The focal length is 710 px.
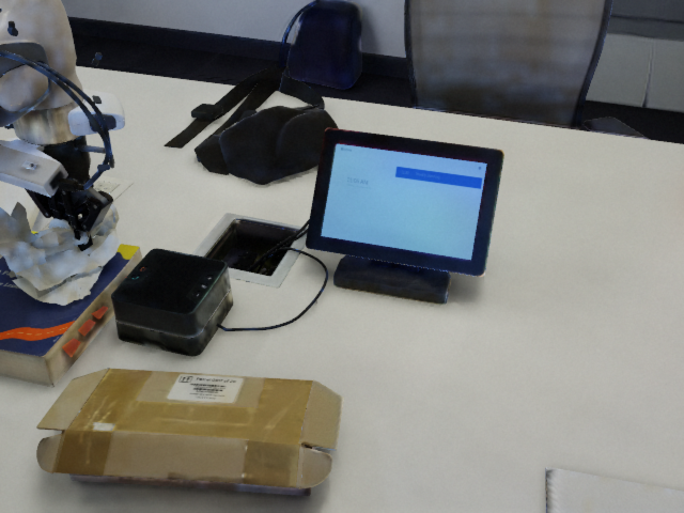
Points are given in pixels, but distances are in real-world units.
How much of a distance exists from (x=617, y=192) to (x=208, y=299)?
2.516 ft

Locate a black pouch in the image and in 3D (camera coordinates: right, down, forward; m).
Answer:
(292,146), at (-0.090, -0.199, 1.292)

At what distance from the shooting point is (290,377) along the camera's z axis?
89.3 centimetres

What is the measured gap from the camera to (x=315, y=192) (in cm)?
103.1

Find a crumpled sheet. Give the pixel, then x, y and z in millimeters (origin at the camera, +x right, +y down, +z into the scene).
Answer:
(56, 260), at (-387, 5, 964)

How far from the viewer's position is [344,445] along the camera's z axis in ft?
2.65

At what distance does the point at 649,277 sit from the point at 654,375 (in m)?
0.21

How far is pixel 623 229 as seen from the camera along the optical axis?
1.17 meters

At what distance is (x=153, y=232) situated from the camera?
3.771 ft

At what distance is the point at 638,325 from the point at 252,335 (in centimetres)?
53.0

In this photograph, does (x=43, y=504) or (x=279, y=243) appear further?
(x=279, y=243)

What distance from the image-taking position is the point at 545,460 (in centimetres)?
79.6

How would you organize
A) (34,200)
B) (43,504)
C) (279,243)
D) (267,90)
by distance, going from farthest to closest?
(267,90)
(279,243)
(34,200)
(43,504)

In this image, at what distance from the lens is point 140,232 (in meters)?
1.15

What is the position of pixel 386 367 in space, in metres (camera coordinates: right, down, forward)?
(0.057, 0.142, 0.910)

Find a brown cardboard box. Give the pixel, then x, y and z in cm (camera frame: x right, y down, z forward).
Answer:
(182, 424), at (-16.7, 17.6, 74.1)

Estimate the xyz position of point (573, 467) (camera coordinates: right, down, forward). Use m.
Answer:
(0.256, 0.234, 0.788)

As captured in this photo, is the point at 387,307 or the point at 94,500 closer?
the point at 94,500

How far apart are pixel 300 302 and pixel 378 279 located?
0.12 meters

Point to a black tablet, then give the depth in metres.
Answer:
(408,248), 1.000 metres

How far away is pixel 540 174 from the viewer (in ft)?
4.32
